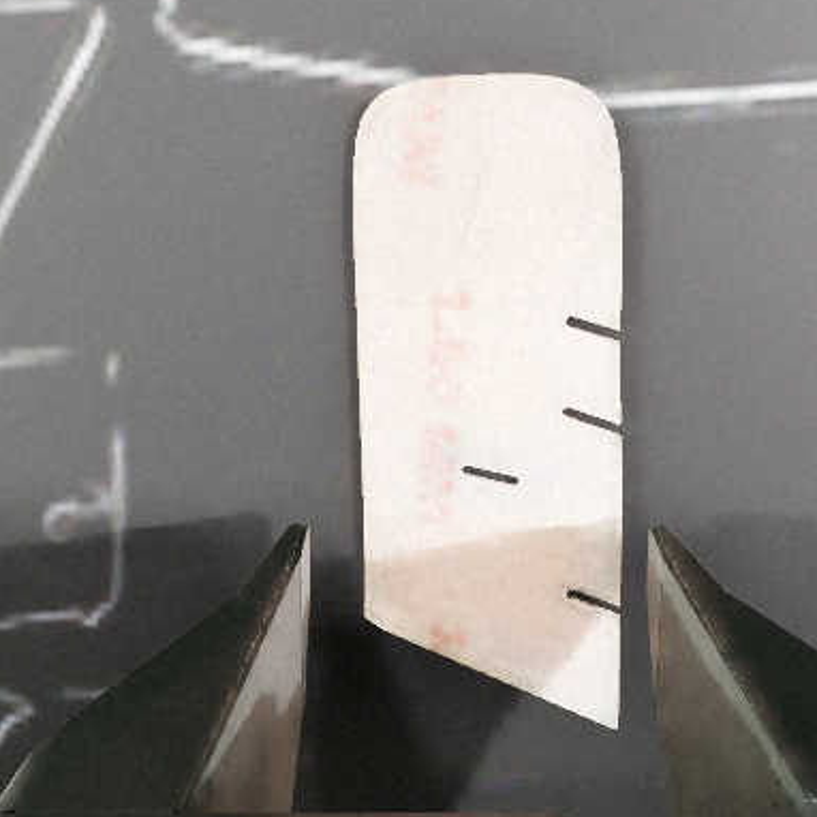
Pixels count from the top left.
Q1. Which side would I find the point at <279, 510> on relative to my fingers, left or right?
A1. left

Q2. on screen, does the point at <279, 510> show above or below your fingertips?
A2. above

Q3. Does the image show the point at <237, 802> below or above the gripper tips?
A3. below

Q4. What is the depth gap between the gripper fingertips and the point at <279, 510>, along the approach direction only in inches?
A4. 0.4 inches

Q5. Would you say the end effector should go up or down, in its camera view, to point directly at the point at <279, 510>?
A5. up

